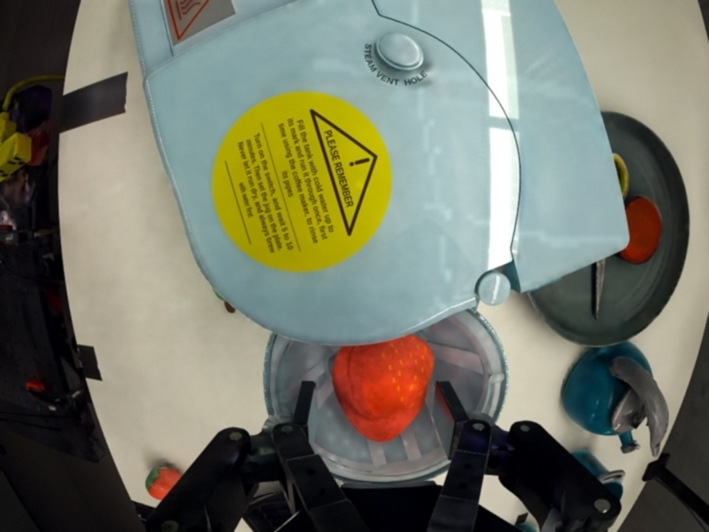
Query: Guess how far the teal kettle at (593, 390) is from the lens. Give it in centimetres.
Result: 31.8 centimeters
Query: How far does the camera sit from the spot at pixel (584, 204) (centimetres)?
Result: 12.0 centimeters
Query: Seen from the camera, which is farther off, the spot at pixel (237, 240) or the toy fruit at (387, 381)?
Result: The toy fruit at (387, 381)
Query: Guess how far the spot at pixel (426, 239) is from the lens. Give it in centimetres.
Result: 12.4 centimeters
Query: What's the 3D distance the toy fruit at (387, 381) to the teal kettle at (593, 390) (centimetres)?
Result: 31.6 centimeters
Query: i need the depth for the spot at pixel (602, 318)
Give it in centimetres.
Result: 33.7 centimeters
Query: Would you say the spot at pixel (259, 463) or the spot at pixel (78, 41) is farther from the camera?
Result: The spot at pixel (78, 41)
